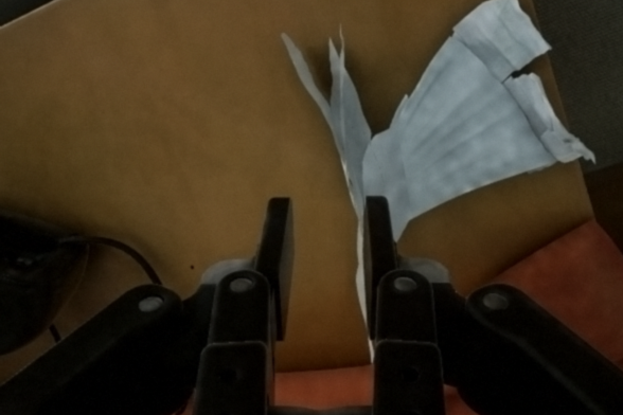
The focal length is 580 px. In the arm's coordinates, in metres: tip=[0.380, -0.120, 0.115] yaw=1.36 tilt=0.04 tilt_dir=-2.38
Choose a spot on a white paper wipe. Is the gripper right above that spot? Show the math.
White paper wipe: pixel (464, 91)
Where the gripper would land: (336, 132)
Gap right in the image ≈ 0.050 m
Gap up in the image ≈ 0.018 m
Image right, in the arm's axes = (cos(yaw), sin(yaw)) = (cos(1.36), sin(1.36)) = (0.209, 0.978)
Image up, in the arm's axes = (-sin(yaw), cos(yaw)) = (-0.978, 0.209)
Move = gap right × image right + gap up × image up = 0.050 × (0.209, 0.978) + 0.018 × (-0.978, 0.209) = (-0.007, 0.053) m
Goal = tip + move = (0.380, -0.120) + (-0.007, 0.053) = (0.373, -0.067) m
Distance to move = √((-0.007)² + 0.053²) = 0.053 m
Lined up (within 0.02 m)? 0.053 ≥ 0.02, so no
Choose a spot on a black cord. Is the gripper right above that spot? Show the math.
Black cord: pixel (150, 274)
Where the gripper would land: (336, 132)
Gap right in the image ≈ -0.091 m
Gap up in the image ≈ -0.080 m
Image right, in the arm's axes = (cos(yaw), sin(yaw)) = (cos(1.36), sin(1.36)) = (0.209, 0.978)
Image up, in the arm's axes = (-sin(yaw), cos(yaw)) = (-0.978, 0.209)
Move = gap right × image right + gap up × image up = -0.091 × (0.209, 0.978) + (-0.080) × (-0.978, 0.209) = (0.059, -0.106) m
Goal = tip + move = (0.380, -0.120) + (0.059, -0.106) = (0.439, -0.226) m
Distance to move = √(0.059² + (-0.106)²) = 0.121 m
Lined up (within 0.02 m)? 0.121 ≥ 0.02, so no
